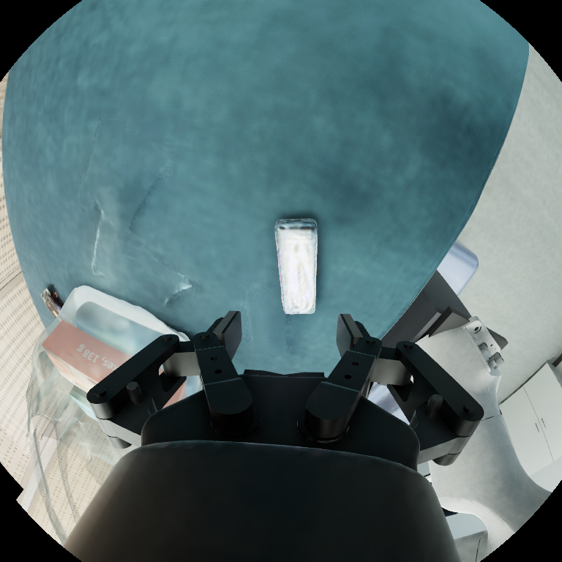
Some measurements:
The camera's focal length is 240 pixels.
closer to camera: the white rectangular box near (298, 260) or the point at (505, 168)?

the white rectangular box near (298, 260)

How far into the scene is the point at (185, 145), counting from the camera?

~18.5 centimetres

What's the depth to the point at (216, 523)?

~1.4 centimetres

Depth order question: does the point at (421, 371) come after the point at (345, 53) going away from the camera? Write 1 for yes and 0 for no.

0

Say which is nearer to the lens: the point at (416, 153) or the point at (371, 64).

the point at (371, 64)

